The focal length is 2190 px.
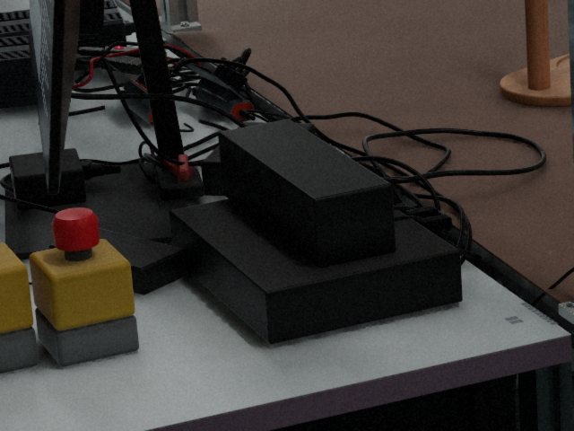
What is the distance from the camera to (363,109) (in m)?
2.49

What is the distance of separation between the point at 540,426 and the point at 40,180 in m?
0.57

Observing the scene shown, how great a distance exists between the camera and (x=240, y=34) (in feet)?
9.34

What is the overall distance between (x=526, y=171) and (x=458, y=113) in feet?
0.86

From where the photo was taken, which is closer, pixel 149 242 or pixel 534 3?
pixel 149 242

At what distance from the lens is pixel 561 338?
1861mm

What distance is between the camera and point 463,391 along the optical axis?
188.8cm

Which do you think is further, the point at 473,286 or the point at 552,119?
the point at 552,119

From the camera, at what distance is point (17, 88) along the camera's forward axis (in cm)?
262.3

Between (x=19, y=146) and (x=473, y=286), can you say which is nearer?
(x=473, y=286)

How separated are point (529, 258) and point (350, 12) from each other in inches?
38.10

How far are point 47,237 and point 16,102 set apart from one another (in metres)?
0.49

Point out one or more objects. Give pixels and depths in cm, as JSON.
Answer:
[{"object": "wooden mug tree", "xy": [552, 74], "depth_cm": 252.3}, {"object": "monitor", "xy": [57, 29], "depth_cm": 195.5}, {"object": "black box", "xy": [322, 228], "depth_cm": 189.4}, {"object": "emergency stop button", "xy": [73, 305], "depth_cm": 185.8}, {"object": "black cables", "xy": [191, 74], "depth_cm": 268.0}]

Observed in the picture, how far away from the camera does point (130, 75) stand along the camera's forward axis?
2738 mm

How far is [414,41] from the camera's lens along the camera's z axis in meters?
2.75

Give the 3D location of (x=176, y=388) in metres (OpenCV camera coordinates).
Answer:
(-0.092, 0.143, 1.816)

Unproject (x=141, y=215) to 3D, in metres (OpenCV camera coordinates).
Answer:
(-0.147, 0.000, 2.209)

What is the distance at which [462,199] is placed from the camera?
7.135 ft
